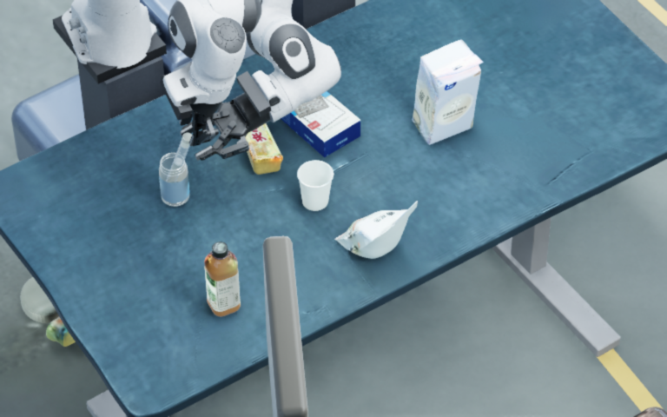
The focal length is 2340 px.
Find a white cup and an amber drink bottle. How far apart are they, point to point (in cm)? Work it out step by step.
White cup: at (308, 174), depth ≈ 480.5 cm
Amber drink bottle: at (227, 302), depth ≈ 459.2 cm
Gap across the image ≈ 29.9 cm
Depth gap = 480.5 − 459.2 = 21.3 cm
Distance = √(gap across the image² + depth gap²) = √(29.9² + 21.3²) = 36.7 cm
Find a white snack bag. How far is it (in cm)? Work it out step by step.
Pixel: (379, 239)
Opposite edges: (373, 213), (389, 251)
Span in pixels = √((389 − 373)² + (251 − 213)²) = 41 px
Real span ≈ 8.5 cm
Depth = focal length × real span ÷ span in pixels = 2340 × 8.5 ÷ 41 = 485.1 cm
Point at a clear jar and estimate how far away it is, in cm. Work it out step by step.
Pixel: (177, 192)
Opposite edges: (172, 153), (175, 206)
Span in pixels = √((175 − 172)² + (206 − 153)²) = 53 px
Real span ≈ 11.4 cm
Depth = focal length × real span ÷ span in pixels = 2340 × 11.4 ÷ 53 = 503.3 cm
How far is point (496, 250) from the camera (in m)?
5.692
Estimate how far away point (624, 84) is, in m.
5.039
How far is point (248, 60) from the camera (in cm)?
509.1
